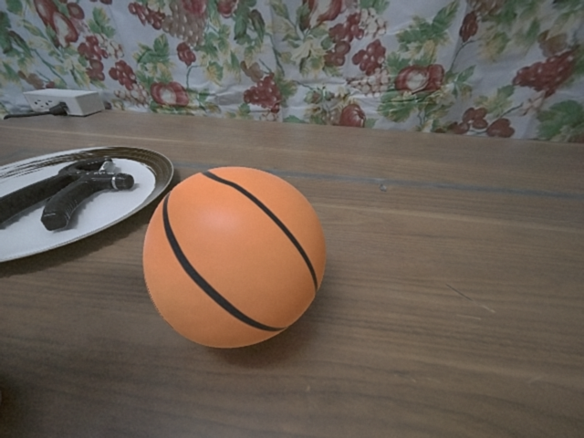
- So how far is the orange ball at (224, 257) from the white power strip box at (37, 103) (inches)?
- around 31.6 inches
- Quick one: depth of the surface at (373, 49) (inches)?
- around 18.9 inches
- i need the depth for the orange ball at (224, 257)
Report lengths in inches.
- around 3.9 inches
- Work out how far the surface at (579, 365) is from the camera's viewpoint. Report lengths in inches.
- around 6.4 inches
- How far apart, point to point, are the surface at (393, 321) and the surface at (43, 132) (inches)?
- around 28.1 inches
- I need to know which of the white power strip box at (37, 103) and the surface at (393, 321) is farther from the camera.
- the white power strip box at (37, 103)
